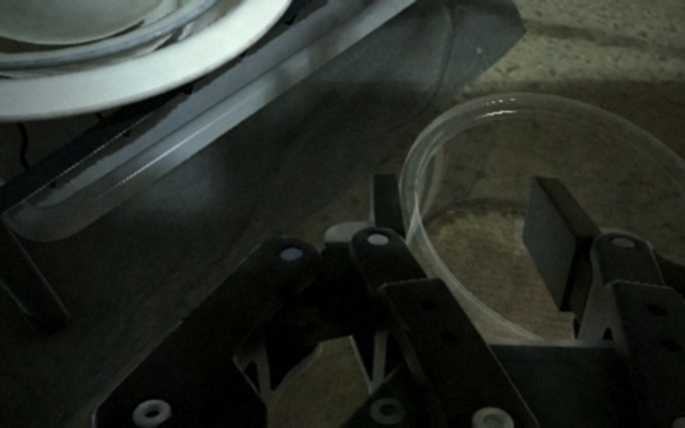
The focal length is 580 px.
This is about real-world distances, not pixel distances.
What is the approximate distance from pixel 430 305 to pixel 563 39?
0.40m

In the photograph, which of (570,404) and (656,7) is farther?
(656,7)

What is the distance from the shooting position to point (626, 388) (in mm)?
87

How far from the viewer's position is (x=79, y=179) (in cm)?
27.1

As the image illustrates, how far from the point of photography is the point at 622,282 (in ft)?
0.34

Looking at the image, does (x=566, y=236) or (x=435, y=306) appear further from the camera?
(x=566, y=236)

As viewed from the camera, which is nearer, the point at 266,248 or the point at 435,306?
the point at 435,306

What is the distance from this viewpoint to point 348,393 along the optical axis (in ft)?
0.85

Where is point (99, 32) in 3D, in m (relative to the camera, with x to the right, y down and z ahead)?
(-0.106, -0.079, 0.253)

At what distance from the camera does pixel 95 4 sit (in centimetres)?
23.5

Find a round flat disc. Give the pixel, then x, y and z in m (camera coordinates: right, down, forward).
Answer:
[499, 249], at (0.083, 0.019, 0.303)

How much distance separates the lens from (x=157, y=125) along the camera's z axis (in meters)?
0.29

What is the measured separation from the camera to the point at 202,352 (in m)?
0.09

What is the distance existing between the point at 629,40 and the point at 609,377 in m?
0.42

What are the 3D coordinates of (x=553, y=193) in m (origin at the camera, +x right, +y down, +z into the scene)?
(0.057, -0.006, 0.155)

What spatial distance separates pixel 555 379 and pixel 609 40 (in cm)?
41.8

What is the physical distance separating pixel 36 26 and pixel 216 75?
0.10 m

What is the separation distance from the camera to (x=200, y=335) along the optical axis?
0.314ft
